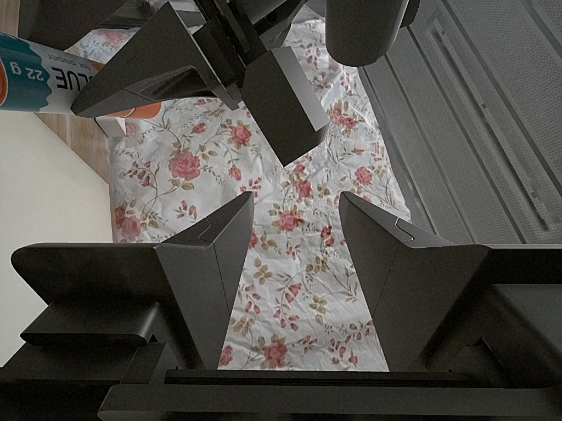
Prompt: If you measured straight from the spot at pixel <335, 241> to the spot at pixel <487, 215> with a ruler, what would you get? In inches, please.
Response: 40.6 in

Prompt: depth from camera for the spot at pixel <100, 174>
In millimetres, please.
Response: 511 mm

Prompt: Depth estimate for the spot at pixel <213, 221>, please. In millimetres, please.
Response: 77 mm

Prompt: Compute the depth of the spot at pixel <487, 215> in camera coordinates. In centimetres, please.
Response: 113.8 cm

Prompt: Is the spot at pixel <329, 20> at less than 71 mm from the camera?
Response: nope

